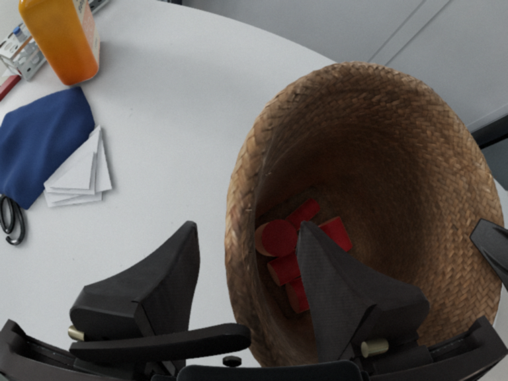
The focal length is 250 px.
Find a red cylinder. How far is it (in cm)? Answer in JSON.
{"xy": [268, 237], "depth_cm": 29.4}
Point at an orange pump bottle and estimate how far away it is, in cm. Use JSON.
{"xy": [73, 57], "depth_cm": 27.2}
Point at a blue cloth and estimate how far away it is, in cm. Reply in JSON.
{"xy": [32, 155], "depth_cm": 27.3}
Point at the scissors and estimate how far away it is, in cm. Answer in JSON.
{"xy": [22, 226], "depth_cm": 25.9}
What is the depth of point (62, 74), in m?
0.29
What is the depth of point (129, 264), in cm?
29.8
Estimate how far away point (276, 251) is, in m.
0.29
